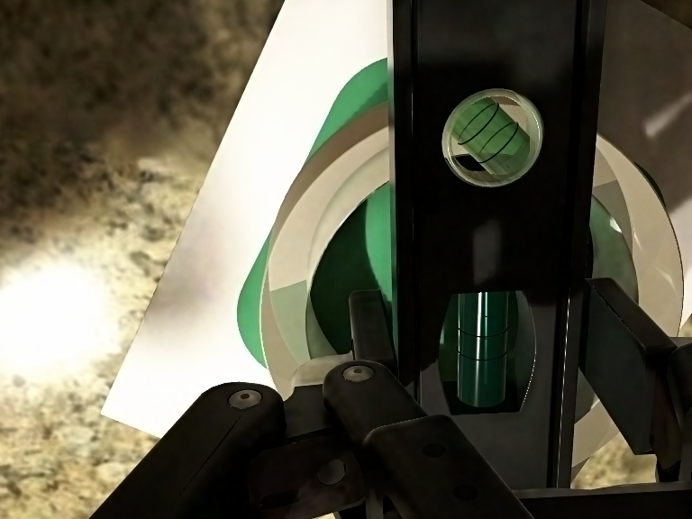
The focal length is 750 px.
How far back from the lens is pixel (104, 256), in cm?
27.0 cm, roughly.
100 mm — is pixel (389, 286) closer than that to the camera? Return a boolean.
False
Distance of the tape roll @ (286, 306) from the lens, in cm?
Around 17.2 cm.
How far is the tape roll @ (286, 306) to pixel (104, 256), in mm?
Best guess: 123 mm.
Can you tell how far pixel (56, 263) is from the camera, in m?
Roughly 0.271 m.
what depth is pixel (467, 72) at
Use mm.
Depth: 139 mm.
